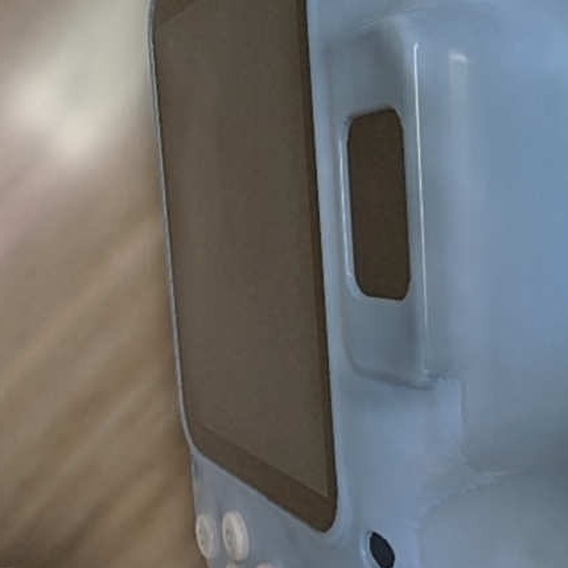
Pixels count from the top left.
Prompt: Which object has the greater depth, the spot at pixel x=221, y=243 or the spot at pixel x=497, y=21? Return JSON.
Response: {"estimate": "spot at pixel x=221, y=243"}

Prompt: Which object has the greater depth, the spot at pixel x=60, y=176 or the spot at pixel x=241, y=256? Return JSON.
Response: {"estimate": "spot at pixel x=60, y=176"}

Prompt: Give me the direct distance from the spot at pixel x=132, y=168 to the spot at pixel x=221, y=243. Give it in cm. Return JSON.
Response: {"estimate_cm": 3.2}

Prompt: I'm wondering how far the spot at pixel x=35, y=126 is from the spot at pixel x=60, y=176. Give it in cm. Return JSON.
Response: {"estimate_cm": 0.6}

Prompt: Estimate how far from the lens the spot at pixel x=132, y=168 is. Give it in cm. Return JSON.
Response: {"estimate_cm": 11.2}

